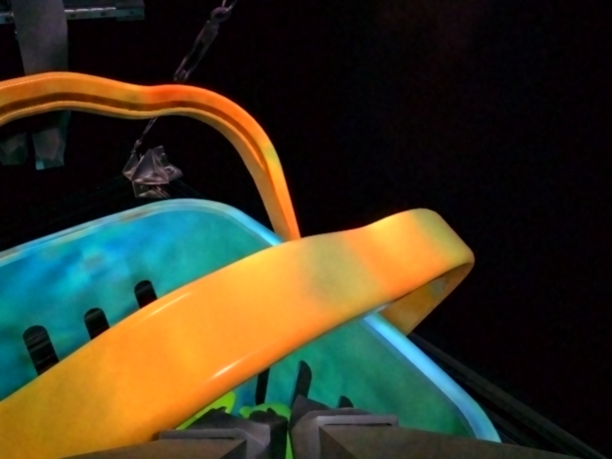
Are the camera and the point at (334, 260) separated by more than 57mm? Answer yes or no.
yes
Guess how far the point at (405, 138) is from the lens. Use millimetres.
289mm
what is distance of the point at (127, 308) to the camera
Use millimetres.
290mm
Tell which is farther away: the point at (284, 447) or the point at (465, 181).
the point at (465, 181)
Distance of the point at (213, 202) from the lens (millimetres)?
283mm
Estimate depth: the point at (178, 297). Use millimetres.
84mm
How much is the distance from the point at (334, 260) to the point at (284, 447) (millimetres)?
38mm
